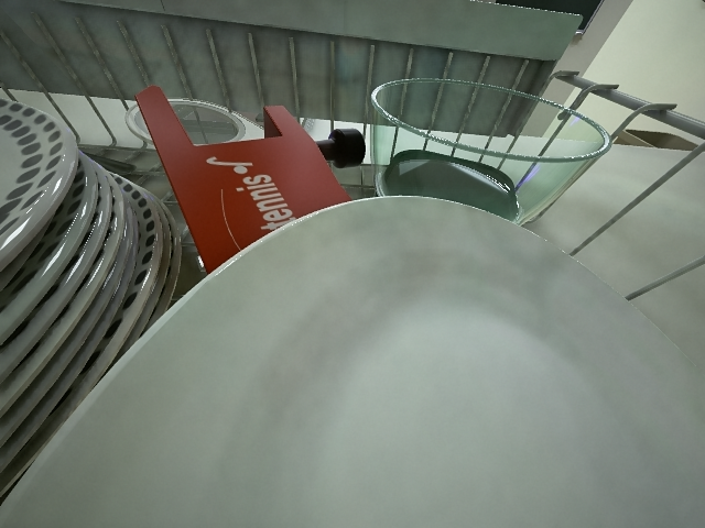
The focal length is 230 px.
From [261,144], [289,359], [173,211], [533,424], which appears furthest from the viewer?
[173,211]

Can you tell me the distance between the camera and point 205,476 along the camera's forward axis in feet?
0.143

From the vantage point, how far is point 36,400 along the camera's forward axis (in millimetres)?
63

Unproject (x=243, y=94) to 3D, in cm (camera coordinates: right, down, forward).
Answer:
(-11.3, -17.7, 23.5)

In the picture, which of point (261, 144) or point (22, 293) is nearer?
point (22, 293)

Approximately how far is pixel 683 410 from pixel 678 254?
0.190 m

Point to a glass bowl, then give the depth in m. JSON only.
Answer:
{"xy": [467, 138], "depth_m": 0.226}

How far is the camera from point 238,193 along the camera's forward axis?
10.7 cm

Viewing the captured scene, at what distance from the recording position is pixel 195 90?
0.233m

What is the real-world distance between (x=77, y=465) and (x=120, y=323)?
0.245ft

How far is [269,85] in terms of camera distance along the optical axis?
0.754 feet

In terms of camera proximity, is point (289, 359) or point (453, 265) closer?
point (289, 359)

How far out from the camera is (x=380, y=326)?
0.276ft

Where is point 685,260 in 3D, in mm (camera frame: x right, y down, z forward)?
(289, -3, 196)

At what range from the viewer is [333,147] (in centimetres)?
18.2

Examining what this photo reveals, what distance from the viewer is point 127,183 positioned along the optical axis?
14.9cm

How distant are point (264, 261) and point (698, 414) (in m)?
0.190

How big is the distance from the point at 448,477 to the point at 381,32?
287mm
